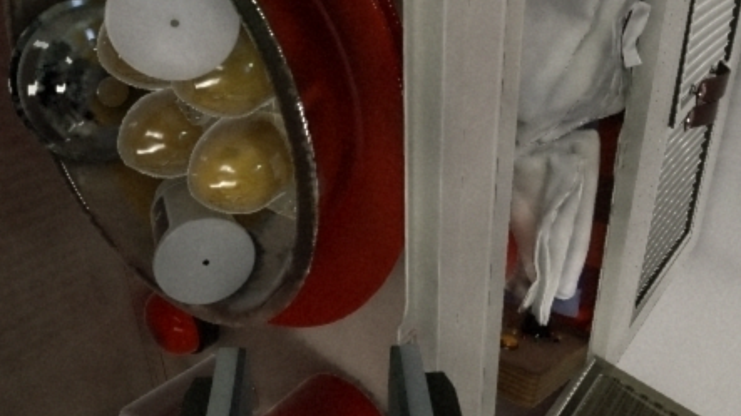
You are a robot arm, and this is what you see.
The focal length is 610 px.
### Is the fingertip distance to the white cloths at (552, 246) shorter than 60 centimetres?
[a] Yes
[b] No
[a] Yes

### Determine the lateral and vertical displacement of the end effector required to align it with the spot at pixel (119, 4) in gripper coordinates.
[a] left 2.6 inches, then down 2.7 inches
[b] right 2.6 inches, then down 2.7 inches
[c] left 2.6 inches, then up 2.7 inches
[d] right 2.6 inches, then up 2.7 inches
[c] left 2.6 inches, then up 2.7 inches

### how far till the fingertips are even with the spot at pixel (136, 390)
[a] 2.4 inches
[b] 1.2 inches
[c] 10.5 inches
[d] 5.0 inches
[c] 10.5 inches

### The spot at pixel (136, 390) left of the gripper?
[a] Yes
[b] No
[a] Yes

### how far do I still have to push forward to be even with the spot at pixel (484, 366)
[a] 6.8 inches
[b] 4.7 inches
[b] 4.7 inches

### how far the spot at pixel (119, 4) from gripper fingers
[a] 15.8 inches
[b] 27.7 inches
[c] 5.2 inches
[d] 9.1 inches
[c] 5.2 inches

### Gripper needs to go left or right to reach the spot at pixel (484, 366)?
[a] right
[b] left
[a] right

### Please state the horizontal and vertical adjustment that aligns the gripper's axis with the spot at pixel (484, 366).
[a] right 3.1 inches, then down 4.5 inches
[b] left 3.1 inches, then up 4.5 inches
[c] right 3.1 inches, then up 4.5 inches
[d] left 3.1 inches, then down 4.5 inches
[a] right 3.1 inches, then down 4.5 inches

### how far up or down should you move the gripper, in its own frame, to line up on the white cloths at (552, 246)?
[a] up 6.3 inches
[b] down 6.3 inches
[b] down 6.3 inches

